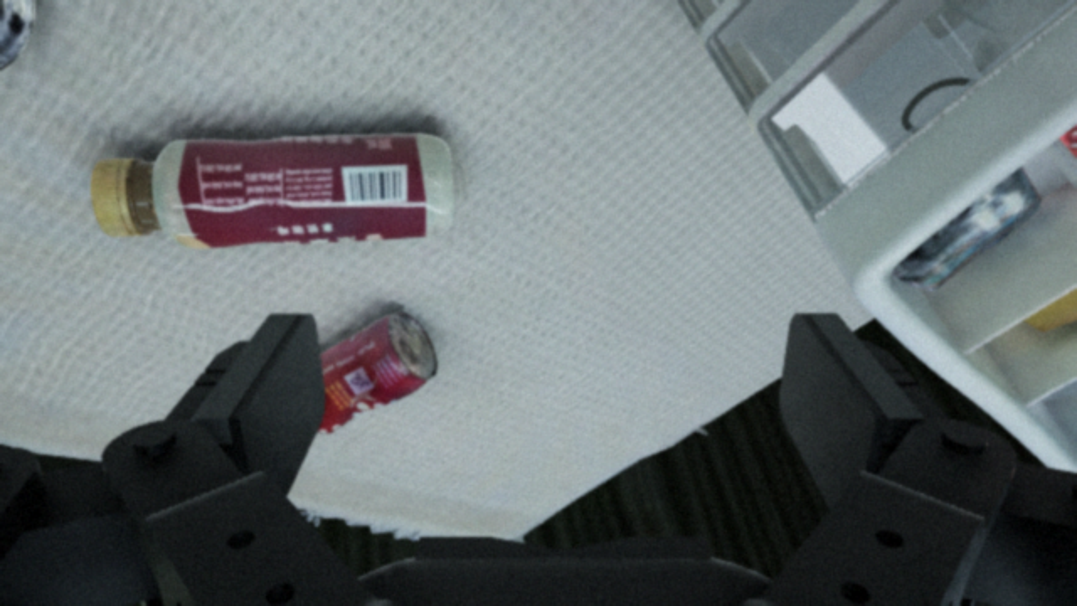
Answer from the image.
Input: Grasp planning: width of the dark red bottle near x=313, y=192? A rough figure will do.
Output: 2 inches
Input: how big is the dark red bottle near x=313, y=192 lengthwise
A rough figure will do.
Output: 6 inches
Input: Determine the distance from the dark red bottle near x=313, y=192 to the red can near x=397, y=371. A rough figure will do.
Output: 6 inches
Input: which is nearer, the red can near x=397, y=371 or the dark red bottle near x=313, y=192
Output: the dark red bottle
